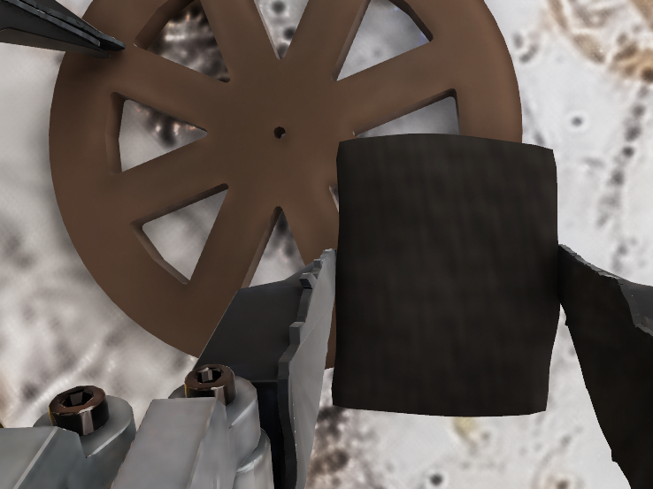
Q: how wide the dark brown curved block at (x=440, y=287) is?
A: 45 mm.
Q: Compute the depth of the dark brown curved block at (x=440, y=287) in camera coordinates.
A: 123 mm.
